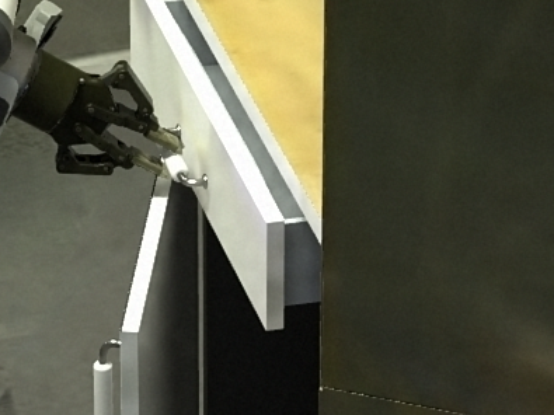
**Question:** What's the distance from my viewpoint to the spot at (288,89)?
A. 7.3 m
B. 2.4 m
C. 4.2 m
**Answer:** C

**Question:** Tell me if the spot at (129,87) is beyond 10 m from the camera.
A. No
B. Yes
**Answer:** A

**Question:** Judge whether the spot at (167,377) lies more than 6 m away from the camera.
A. Yes
B. No
**Answer:** B

**Question:** how far between the spot at (129,87) and the spot at (471,77)
A. 1.3 m
B. 0.4 m
C. 0.6 m
D. 0.9 m
**Answer:** D

**Question:** Please compute the straight-line distance between the spot at (157,208) and the spot at (288,89).
A. 0.4 m
B. 0.2 m
**Answer:** B

